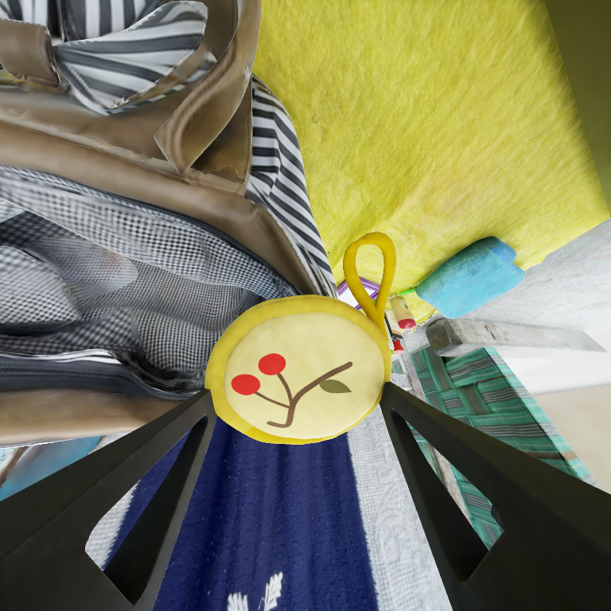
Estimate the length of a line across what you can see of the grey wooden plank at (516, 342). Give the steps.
Actual size ≈ 10.2 cm
Endpoints: (516, 357), (517, 322)
Size in pixels = √((517 - 516)² + (357 - 322)²) = 35 px
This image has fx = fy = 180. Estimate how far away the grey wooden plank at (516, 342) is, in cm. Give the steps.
Depth = focal length · actual size / size in pixels = 180 · 10.2 / 35 = 52.5 cm
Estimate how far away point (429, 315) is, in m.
0.463
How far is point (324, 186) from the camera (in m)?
0.219
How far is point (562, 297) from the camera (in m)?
0.435
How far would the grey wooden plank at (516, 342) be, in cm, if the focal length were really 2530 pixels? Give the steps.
Depth = focal length · actual size / size in pixels = 2530 · 10.2 / 35 = 737.3 cm
